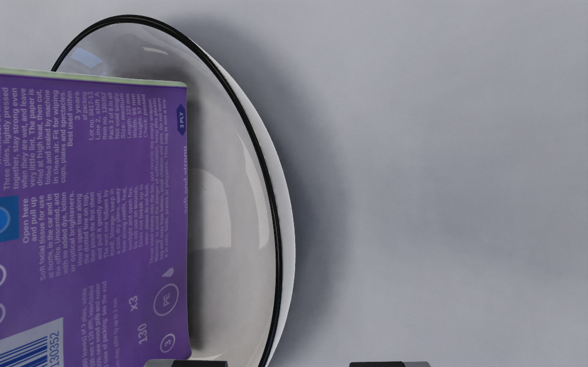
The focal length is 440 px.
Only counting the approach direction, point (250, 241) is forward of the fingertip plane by 0.096 m.
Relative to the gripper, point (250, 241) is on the left.
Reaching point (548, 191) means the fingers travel 0.074 m right, 0.034 m up and 0.041 m forward.
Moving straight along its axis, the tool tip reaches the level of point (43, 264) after 0.054 m.
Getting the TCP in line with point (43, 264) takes 0.077 m left and 0.009 m up.
